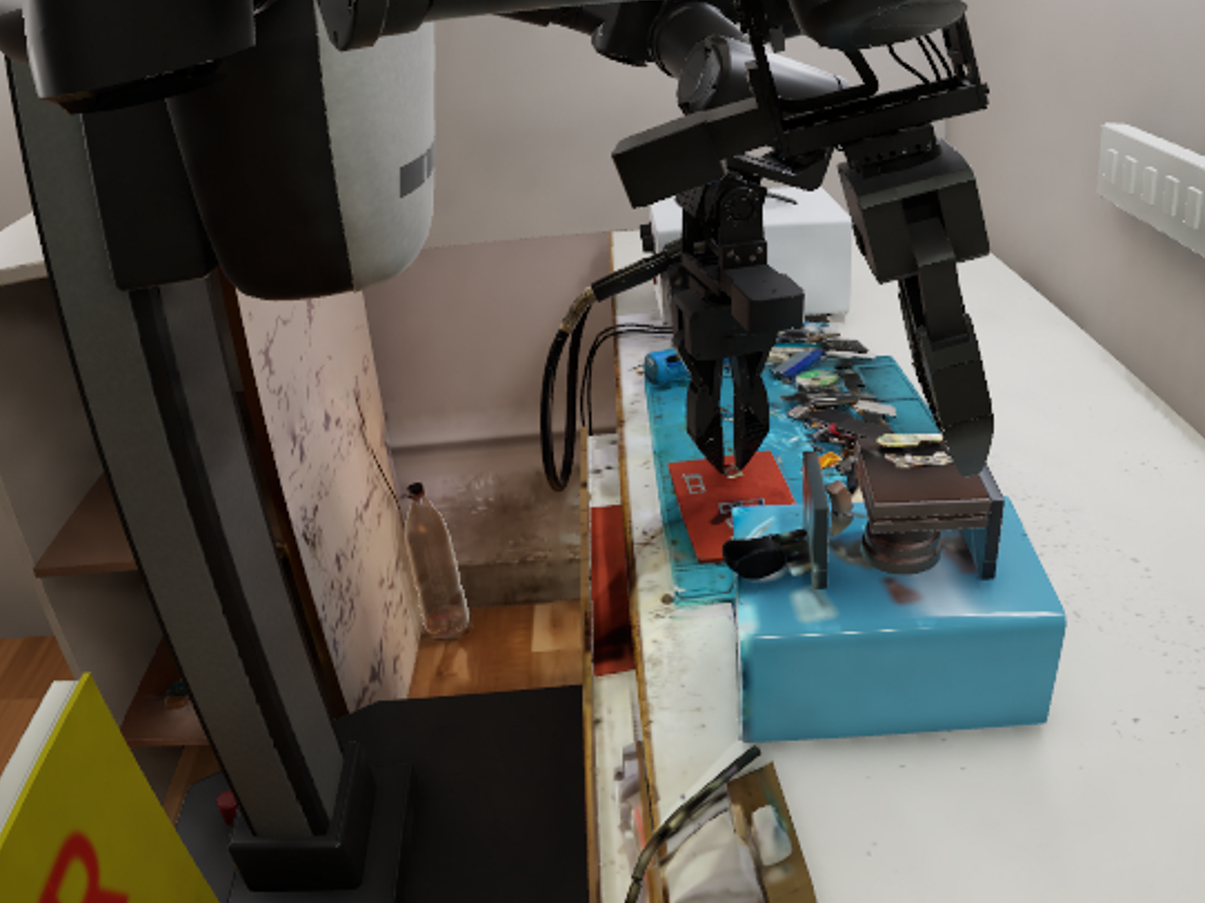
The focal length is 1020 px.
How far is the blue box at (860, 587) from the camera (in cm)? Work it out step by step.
True span ≈ 20.9 cm
Edge pixels: (735, 596), (1046, 574)
Apparent span = √((1046 - 735)² + (596 - 574)²) = 312 px
Depth = focal length × true span / apparent span = 1020 × 20.9 / 312 = 68.3 cm
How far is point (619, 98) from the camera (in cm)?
164.0
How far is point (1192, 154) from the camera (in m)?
0.96
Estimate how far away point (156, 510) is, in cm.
81.0
